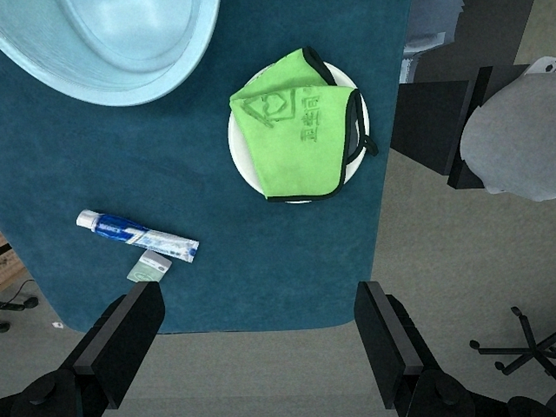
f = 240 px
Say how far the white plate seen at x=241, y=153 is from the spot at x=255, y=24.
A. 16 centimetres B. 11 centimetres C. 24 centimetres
A. 16 centimetres
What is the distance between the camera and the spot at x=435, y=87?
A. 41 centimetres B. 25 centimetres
A. 41 centimetres
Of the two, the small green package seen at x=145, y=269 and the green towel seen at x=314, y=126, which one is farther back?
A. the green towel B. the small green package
B. the small green package
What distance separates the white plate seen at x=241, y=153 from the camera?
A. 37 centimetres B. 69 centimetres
A. 37 centimetres
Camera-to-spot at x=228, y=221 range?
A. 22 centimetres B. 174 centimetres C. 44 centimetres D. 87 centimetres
C. 44 centimetres
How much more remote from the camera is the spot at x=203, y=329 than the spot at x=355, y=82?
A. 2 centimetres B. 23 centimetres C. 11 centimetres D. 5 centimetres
B. 23 centimetres
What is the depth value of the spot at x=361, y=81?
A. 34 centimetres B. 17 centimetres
A. 34 centimetres
